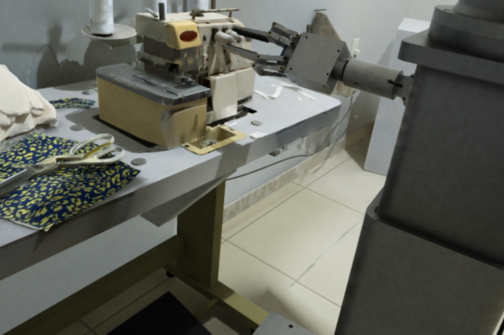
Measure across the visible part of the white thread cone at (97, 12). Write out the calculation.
True size ≈ 4.9 cm
Opposite edges: (89, 12), (112, 12)
Size in the image = 112 − 89 = 23 px
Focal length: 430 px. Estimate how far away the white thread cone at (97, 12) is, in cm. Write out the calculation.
Distance from the camera = focal length × true size ÷ size in the image = 430 × 4.9 ÷ 23 = 91.6 cm
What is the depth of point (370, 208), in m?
0.417
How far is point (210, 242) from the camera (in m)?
1.332
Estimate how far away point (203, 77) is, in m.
0.861
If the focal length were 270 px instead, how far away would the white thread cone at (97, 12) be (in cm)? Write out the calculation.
Distance from the camera = focal length × true size ÷ size in the image = 270 × 4.9 ÷ 23 = 57.5 cm
